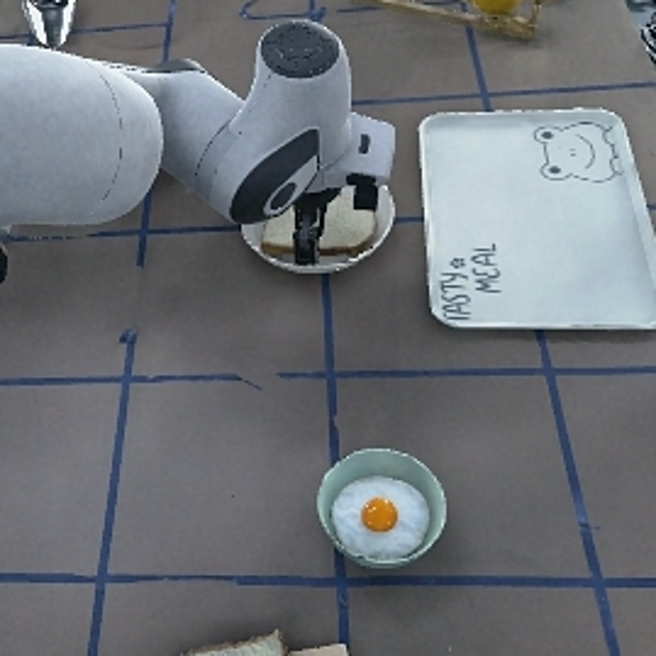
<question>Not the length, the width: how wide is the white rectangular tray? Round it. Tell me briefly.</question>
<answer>Something like 27 cm.</answer>
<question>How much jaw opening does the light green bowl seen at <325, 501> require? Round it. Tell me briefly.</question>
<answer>roughly 12 cm</answer>
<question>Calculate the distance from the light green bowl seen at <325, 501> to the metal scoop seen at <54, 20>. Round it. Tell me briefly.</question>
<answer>About 103 cm, straight-line.</answer>
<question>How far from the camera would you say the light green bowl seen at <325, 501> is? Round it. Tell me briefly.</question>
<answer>Around 78 cm.</answer>
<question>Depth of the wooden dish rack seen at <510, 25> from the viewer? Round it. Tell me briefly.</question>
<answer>Around 121 cm.</answer>
